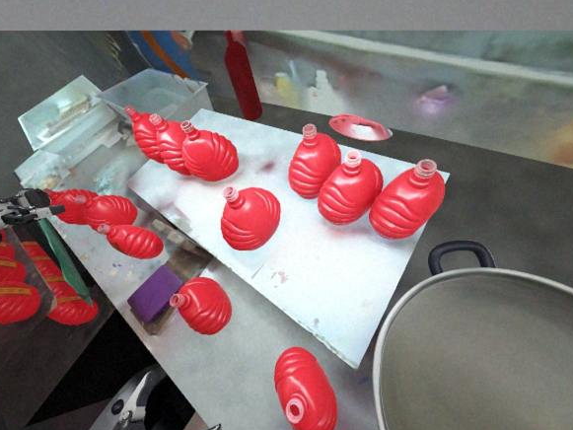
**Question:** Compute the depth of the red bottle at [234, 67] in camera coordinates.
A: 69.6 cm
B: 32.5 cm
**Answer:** A

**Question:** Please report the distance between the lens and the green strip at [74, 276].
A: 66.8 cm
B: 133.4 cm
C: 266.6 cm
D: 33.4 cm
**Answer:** A

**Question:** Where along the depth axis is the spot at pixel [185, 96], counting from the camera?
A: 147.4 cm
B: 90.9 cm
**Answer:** B

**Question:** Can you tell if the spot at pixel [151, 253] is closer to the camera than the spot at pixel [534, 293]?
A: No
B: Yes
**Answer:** A

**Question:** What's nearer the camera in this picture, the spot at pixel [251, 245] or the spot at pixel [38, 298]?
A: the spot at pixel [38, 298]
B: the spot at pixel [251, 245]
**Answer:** B

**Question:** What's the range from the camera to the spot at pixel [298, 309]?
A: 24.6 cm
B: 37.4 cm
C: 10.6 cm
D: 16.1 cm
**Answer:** B

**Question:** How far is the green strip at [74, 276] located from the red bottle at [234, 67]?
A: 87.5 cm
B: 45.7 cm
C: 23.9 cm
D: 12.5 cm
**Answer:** A

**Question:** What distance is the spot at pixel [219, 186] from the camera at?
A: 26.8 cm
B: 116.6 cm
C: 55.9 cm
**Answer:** C

